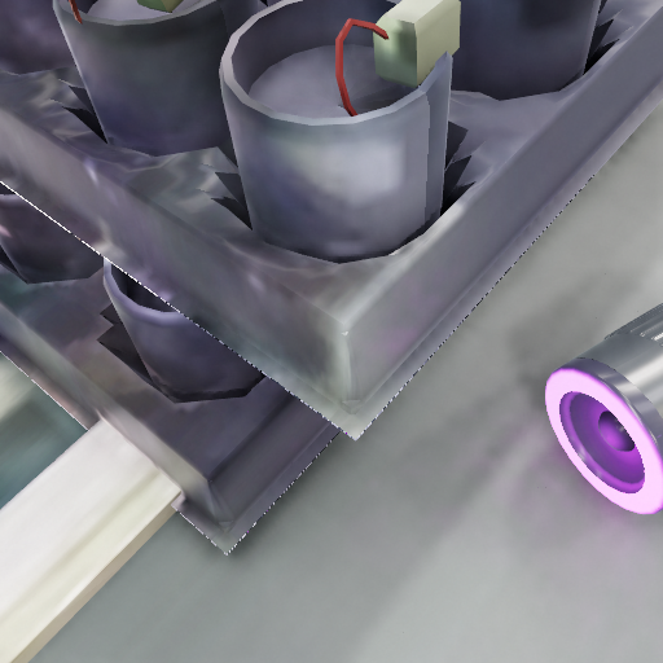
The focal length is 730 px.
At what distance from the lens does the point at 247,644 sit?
249 mm

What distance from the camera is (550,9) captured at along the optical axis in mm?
219

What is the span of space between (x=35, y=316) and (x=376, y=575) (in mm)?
164

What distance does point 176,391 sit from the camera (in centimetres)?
27.4

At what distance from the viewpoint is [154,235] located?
8.93 inches

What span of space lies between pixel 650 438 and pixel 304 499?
125 mm

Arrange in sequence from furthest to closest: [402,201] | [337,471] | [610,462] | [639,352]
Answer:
[337,471] → [610,462] → [639,352] → [402,201]

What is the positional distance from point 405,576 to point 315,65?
6.82 inches

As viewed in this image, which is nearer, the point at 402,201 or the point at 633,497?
the point at 402,201

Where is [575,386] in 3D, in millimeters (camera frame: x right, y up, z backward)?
(83, -19, -247)

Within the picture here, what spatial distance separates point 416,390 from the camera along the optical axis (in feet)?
0.991

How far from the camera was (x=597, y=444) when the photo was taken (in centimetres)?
26.5

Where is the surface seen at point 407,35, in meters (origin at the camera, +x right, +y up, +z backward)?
(0.018, 0.070, -0.174)

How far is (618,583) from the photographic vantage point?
25.2 centimetres

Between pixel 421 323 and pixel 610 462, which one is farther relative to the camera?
pixel 610 462

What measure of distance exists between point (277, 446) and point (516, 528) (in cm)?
9.2

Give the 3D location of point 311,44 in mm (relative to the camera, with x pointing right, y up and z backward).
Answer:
(-6, 85, -216)

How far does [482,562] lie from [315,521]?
0.062 meters

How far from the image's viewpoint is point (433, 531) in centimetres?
26.7

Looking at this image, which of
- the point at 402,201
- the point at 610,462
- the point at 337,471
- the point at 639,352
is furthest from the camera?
the point at 337,471

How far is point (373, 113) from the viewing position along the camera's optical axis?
175 millimetres

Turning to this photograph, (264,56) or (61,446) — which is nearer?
(264,56)

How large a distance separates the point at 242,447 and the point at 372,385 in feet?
0.209
